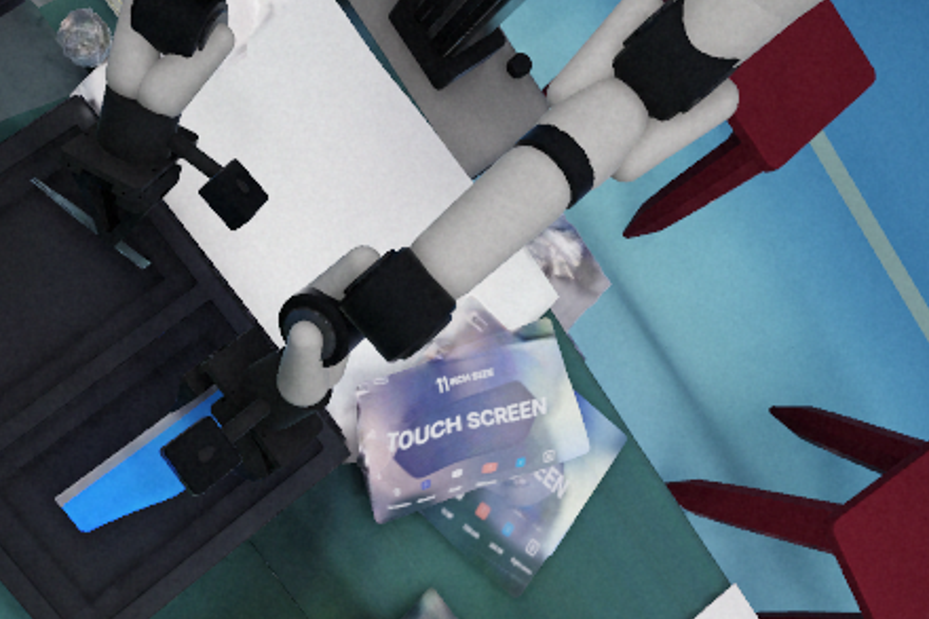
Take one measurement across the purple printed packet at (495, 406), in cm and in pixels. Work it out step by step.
Physical span ≈ 24.8 cm
Edge pixels: (424, 515), (551, 323)
Apparent span = √((551 - 424)² + (515 - 323)²) = 230 px
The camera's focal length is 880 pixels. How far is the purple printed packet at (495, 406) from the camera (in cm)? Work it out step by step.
Distance = focal length · physical span / apparent span = 880 · 24.8 / 230 = 94.9 cm
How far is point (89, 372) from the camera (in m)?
0.763
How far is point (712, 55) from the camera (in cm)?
61.8
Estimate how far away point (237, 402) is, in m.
0.675
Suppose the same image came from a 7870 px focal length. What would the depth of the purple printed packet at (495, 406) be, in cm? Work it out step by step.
Distance = focal length · physical span / apparent span = 7870 · 24.8 / 230 = 848.6 cm
